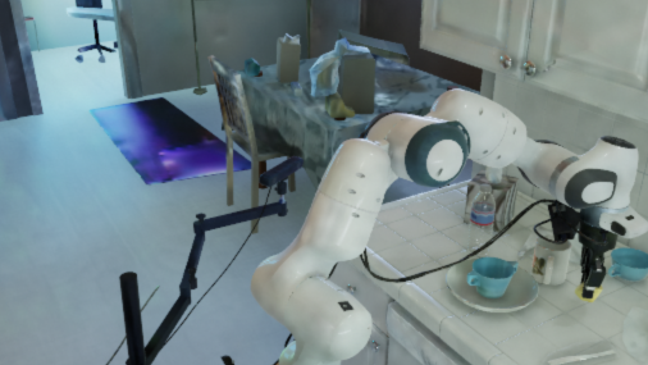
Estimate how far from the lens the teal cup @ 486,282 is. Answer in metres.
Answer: Around 1.59 m.
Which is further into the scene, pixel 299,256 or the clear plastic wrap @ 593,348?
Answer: The clear plastic wrap @ 593,348.
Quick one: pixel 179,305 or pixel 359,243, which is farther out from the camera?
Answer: Pixel 179,305.
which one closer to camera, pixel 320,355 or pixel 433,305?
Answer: Pixel 320,355.
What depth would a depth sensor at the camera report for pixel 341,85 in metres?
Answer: Around 3.25 m.
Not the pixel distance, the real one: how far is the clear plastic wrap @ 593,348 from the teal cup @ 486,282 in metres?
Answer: Around 0.27 m.
